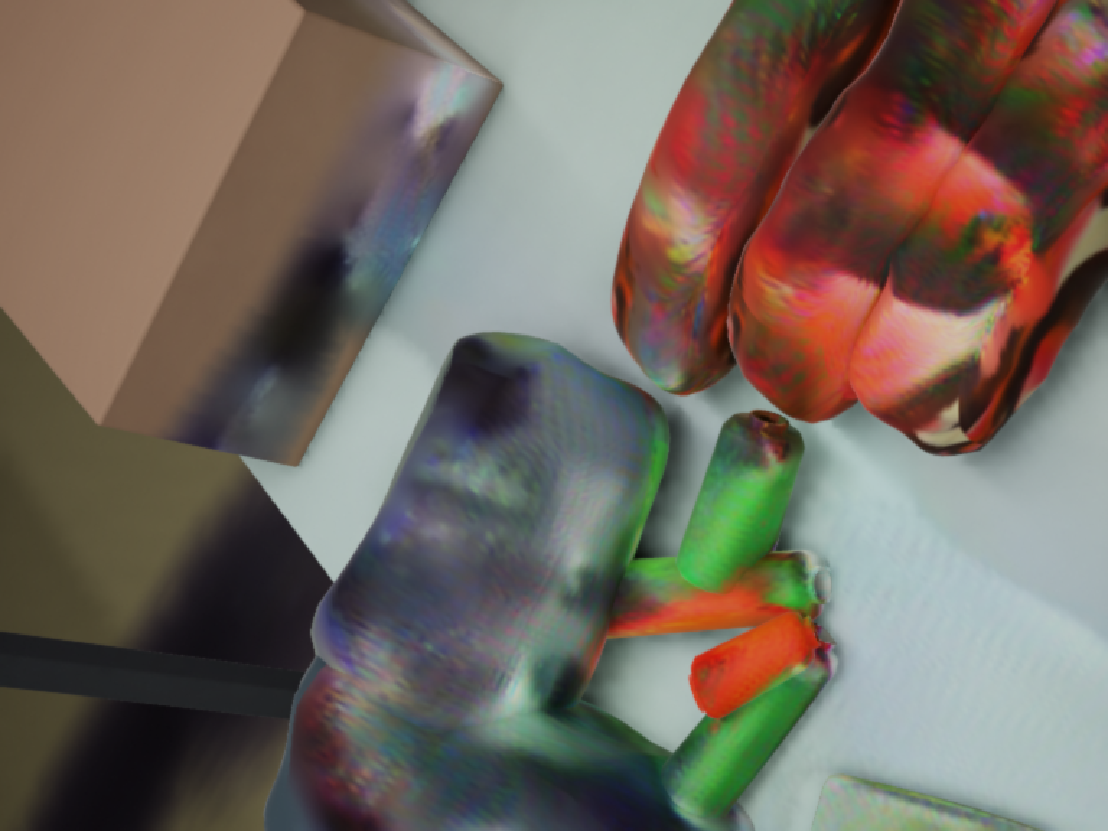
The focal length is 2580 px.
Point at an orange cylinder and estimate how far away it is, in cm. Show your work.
Location: (766, 664)
Endpoints: (692, 695), (816, 633)
Size in pixels = √((816 − 692)² + (695 − 633)²) = 139 px
Actual size ≈ 8.8 cm
Depth = focal length × actual size ÷ size in pixels = 2580 × 8.8 ÷ 139 = 163.3 cm
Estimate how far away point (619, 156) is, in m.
1.858
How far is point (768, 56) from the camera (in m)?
1.654
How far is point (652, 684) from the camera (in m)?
1.751
